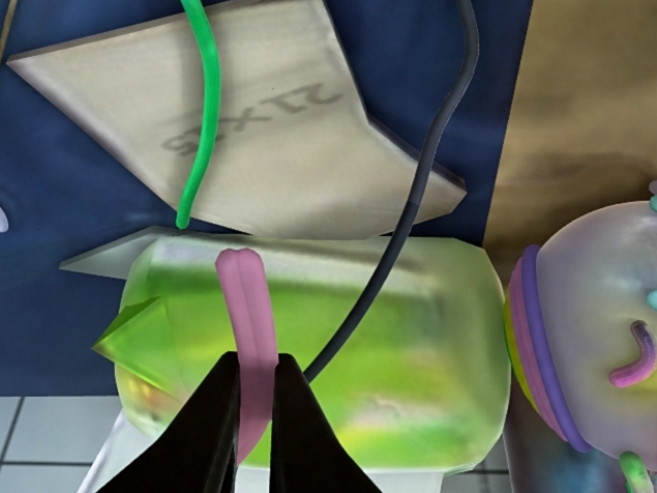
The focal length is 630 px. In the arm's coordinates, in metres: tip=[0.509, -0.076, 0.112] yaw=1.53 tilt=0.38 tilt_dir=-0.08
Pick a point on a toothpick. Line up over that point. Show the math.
Toothpick: pixel (10, 15)
Where the gripper would land: (285, 6)
Error right in the image ≈ -0.094 m
Error up in the image ≈ -0.011 m
Image right, in the arm's axes = (cos(yaw), sin(yaw)) = (cos(1.53), sin(1.53)) = (0.041, 0.999)
Image up, in the arm's axes = (-sin(yaw), cos(yaw)) = (-0.999, 0.041)
Move = error right · image right + error up · image up = -0.094 · (0.041, 0.999) + (-0.011) · (-0.999, 0.041) = (0.007, -0.094) m
New position = tip + move = (0.509, -0.076) + (0.007, -0.094) = (0.516, -0.170) m
Distance to move = √(0.007² + (-0.094)²) = 0.094 m
Lined up before moving (within 0.02 m)? 0.094 ≥ 0.02, so no
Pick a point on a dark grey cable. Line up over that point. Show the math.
Dark grey cable: pixel (362, 301)
Where the gripper would land: (285, 6)
Error right in the image ≈ 0.027 m
Error up in the image ≈ -0.048 m
Image right, in the arm's axes = (cos(yaw), sin(yaw)) = (cos(1.53), sin(1.53)) = (0.041, 0.999)
Image up, in the arm's axes = (-sin(yaw), cos(yaw)) = (-0.999, 0.041)
Move = error right · image right + error up · image up = 0.027 · (0.041, 0.999) + (-0.048) · (-0.999, 0.041) = (0.049, 0.025) m
New position = tip + move = (0.509, -0.076) + (0.049, 0.025) = (0.558, -0.051) m
Distance to move = √(0.049² + 0.025²) = 0.055 m
Lined up before moving (within 0.02 m)? 0.055 ≥ 0.02, so no
